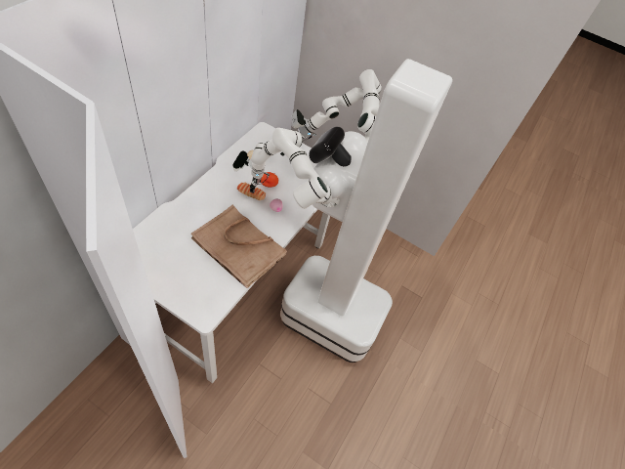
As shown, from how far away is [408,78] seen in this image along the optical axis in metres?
1.364

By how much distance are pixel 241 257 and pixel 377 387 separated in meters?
1.143

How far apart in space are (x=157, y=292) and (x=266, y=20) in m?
1.358

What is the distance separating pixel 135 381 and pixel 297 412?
0.871 meters

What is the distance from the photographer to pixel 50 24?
1.243 meters

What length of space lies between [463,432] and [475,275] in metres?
1.064

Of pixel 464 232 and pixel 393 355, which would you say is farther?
pixel 464 232

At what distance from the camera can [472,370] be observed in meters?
2.683

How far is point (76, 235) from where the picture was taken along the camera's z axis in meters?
1.685

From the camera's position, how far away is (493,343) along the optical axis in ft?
9.221

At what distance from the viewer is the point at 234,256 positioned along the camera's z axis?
2.029 metres

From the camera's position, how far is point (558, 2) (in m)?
1.776

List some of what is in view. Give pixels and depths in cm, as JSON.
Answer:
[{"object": "brown handbag", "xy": [243, 256], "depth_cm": 203.5}]

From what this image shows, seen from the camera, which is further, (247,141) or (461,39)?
(247,141)

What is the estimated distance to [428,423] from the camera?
246.6 centimetres

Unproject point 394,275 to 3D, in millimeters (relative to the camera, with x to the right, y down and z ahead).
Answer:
(543, 270, 3007)

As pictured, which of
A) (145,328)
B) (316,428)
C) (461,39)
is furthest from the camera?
(316,428)

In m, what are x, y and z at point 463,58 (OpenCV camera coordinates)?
(0.710, -0.830, 2.126)
